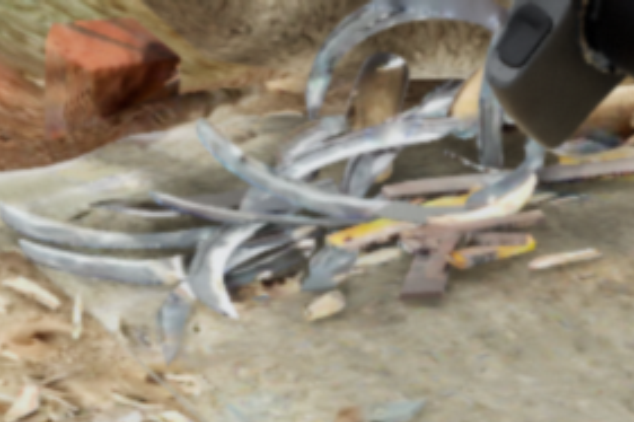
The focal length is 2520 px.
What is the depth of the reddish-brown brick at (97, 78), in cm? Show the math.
Actual span: about 11.0 cm
Edge pixels: (45, 78), (180, 78)
Span in the image = 180 - 45 = 135 px
Distance from the camera = focal length * actual span / span in the image = 2520 * 11.0 / 135 = 205.3 cm
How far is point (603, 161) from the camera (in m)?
1.91
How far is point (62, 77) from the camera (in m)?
2.02
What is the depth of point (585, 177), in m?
1.88
